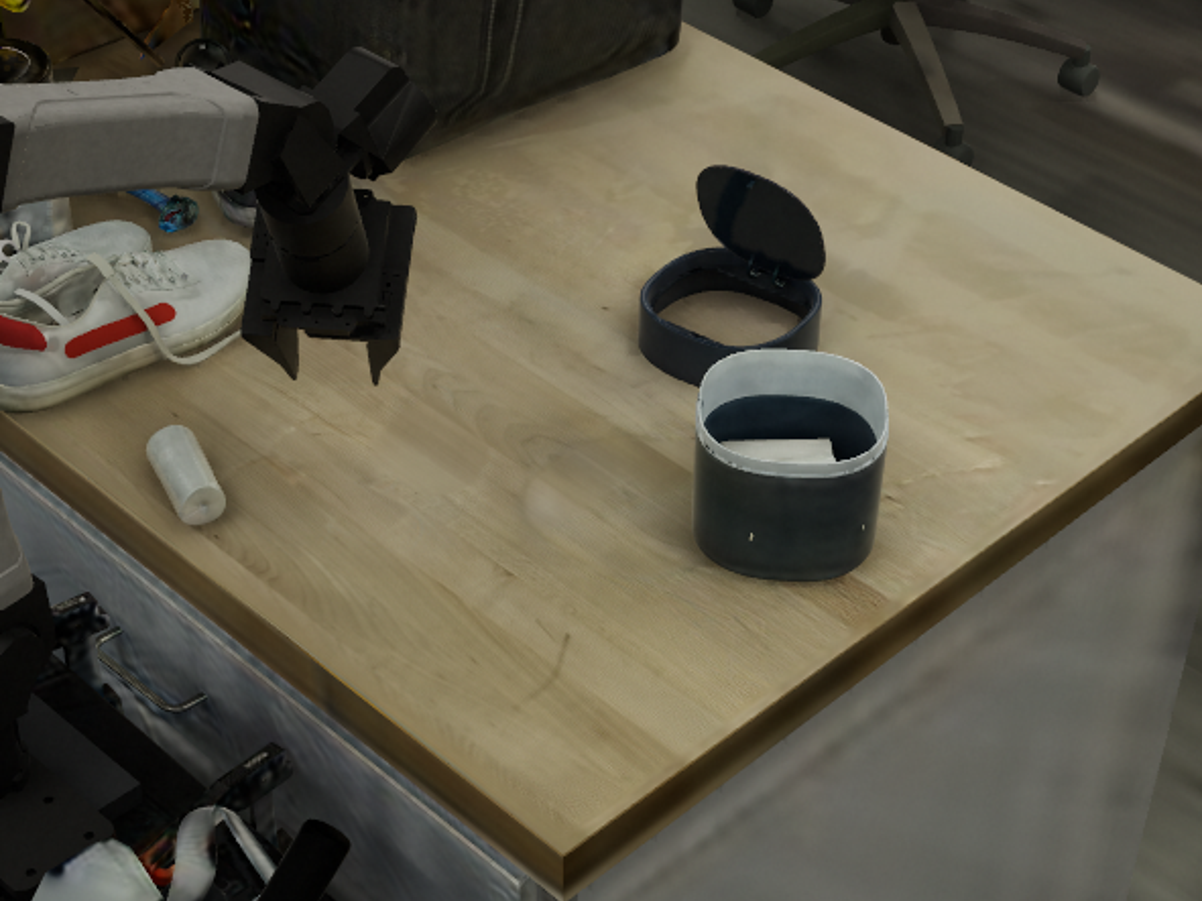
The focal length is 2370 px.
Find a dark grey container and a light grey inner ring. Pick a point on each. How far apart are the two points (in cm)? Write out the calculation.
Dark grey container: pixel (777, 513), depth ≈ 160.2 cm
Light grey inner ring: pixel (784, 373), depth ≈ 169.3 cm
Difference in the image plane ≈ 9.5 cm
Depth difference = 169.3 - 160.2 = 9.1 cm
Total distance = sqrt(difference in the image plane^2 + depth difference^2) = sqrt(9.5^2 + 9.1^2) = 13.2 cm
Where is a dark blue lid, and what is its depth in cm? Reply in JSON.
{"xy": [761, 234], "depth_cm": 185.2}
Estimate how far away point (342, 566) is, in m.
1.62
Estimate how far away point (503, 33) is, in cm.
202.0
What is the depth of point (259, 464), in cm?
170.8
